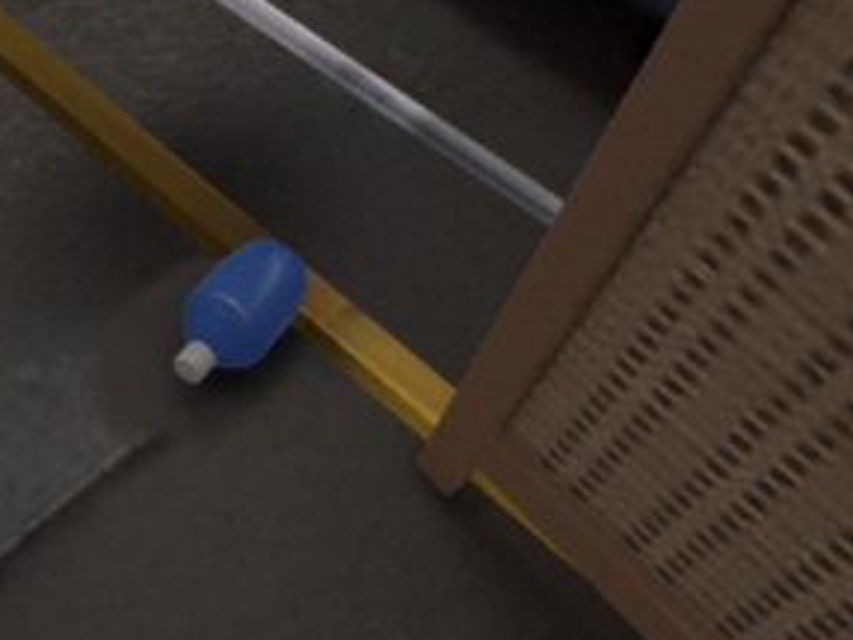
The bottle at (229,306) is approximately 0.062 m in width.
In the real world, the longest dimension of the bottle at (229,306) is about 0.116 m.
